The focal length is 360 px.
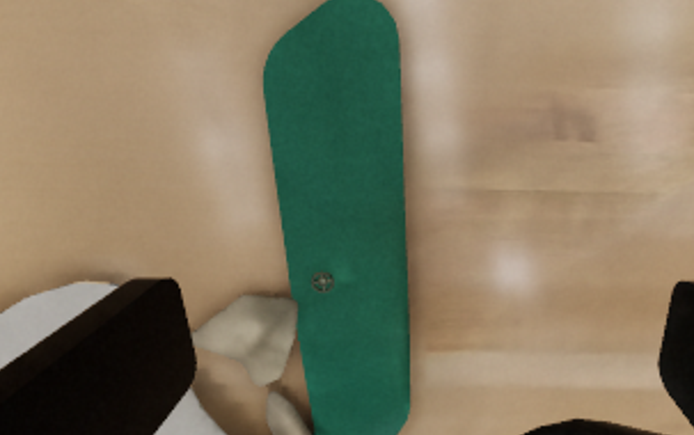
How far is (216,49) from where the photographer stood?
18.2cm

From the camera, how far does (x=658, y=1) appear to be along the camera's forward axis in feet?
0.410

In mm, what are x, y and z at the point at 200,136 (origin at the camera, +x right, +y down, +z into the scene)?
(-68, -44, 202)

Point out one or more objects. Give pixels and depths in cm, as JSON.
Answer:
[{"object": "white cloth", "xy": [266, 326], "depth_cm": 22.8}, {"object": "green cloth", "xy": [340, 81], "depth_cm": 16.8}]

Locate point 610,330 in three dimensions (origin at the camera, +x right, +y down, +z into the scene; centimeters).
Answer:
(16.0, 6.8, 19.5)

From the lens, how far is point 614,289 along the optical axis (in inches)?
7.27

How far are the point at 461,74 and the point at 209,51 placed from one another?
0.120 meters

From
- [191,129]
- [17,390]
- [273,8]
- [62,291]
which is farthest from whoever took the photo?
[62,291]

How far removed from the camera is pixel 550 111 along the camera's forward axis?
0.155 m

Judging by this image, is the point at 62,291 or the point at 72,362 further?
the point at 62,291

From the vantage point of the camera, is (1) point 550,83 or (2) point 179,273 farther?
(2) point 179,273

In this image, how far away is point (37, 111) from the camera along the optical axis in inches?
8.47

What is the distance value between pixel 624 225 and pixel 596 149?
1.87 inches

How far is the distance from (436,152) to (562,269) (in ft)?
0.327

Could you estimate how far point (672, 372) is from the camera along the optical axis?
0.054m

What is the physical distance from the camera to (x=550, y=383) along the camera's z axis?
21.8 centimetres

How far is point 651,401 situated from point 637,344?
4.8 centimetres

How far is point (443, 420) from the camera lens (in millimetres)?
245
